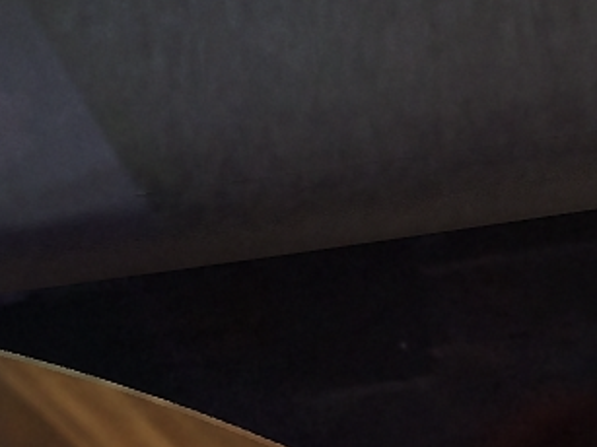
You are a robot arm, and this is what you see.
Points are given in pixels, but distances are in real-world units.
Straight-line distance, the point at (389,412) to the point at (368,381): 4 cm.
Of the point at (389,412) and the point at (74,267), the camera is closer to the point at (74,267).
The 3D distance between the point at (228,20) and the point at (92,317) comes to 45 cm.
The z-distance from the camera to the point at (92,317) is 131 cm.
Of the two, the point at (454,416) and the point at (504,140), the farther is the point at (454,416).
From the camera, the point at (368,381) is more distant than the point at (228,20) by 32 cm.
